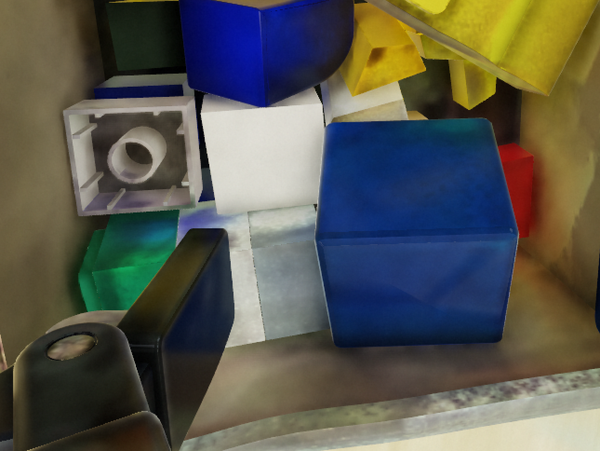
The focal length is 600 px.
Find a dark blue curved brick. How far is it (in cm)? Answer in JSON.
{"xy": [235, 24], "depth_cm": 16.2}
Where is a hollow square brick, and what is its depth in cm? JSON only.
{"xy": [148, 173], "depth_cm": 17.0}
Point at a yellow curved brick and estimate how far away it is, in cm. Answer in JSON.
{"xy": [521, 8], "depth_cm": 16.6}
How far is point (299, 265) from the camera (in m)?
0.167
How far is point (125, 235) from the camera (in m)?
0.169
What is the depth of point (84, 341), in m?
0.069
